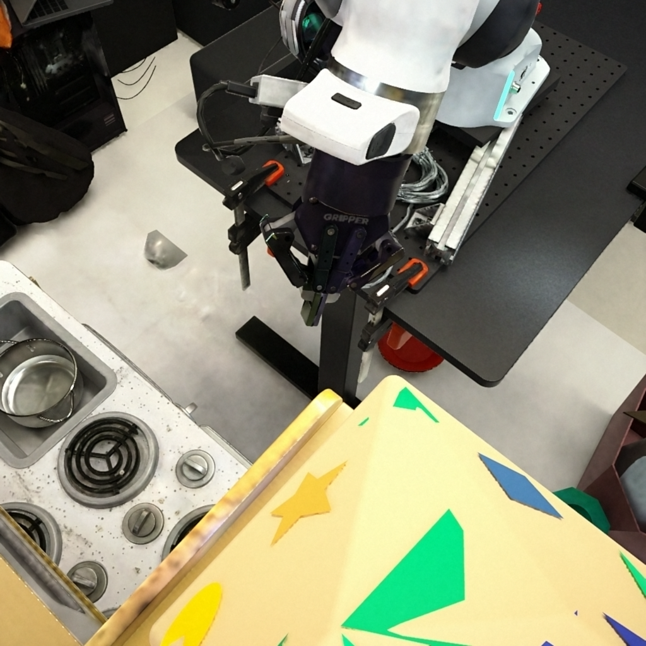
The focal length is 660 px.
How far into the scene is the hob knob at x=144, y=518, counting from the camera (millimeters)? about 846 mm
is point x=293, y=502 behind the silver metal pot at x=34, y=390 depth-wise
(yes/no) no
What's the spatial distance between the silver metal pot at x=34, y=390 and point x=201, y=334 (millimeters)? about 651 mm
